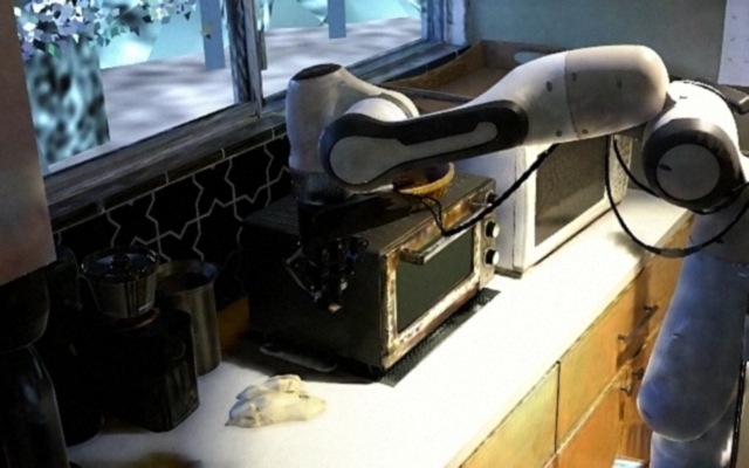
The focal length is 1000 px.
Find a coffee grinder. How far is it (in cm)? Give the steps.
Location: (119, 288)
Endpoints: (128, 245), (151, 431)
Size in pixels = sqrt((151 - 128)^2 + (431 - 245)^2) = 187 px
Physical size ≈ 31.0 cm
Depth = focal length * physical size / size in pixels = 1000 * 31.0 / 187 = 165.8 cm
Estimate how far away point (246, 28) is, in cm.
203.1
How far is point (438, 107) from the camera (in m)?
2.235
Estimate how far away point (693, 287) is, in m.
1.247
